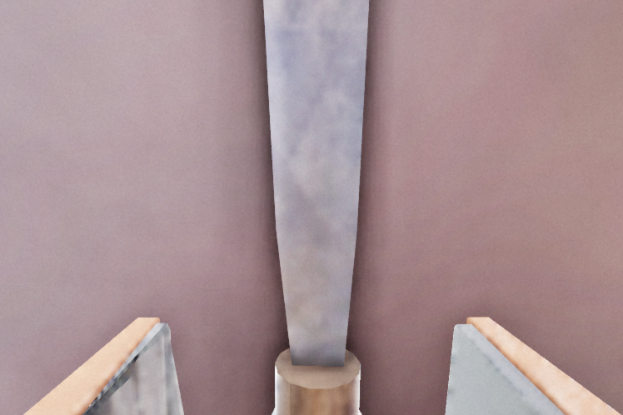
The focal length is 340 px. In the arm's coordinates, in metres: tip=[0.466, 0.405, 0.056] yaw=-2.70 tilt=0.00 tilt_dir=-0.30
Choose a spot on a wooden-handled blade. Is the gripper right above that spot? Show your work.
Wooden-handled blade: at (313, 36)
Where the gripper would land: (310, 338)
Offset right in the image ≈ 0.001 m
Offset up in the image ≈ 0.069 m
Image right, in the arm's axes = (cos(yaw), sin(yaw)) = (cos(-2.70), sin(-2.70)) = (-0.904, -0.427)
Image up, in the arm's axes = (-sin(yaw), cos(yaw)) = (0.427, -0.904)
Move = offset right * image right + offset up * image up = 0.001 * (-0.904, -0.427) + 0.069 * (0.427, -0.904) = (0.029, -0.063) m
Goal = tip + move = (0.466, 0.405) + (0.029, -0.063) = (0.495, 0.342) m
Distance to move = sqrt(0.029^2 + (-0.063)^2) = 0.069 m
Lined up (within 0.02 m)? 0.069 >= 0.02, so no
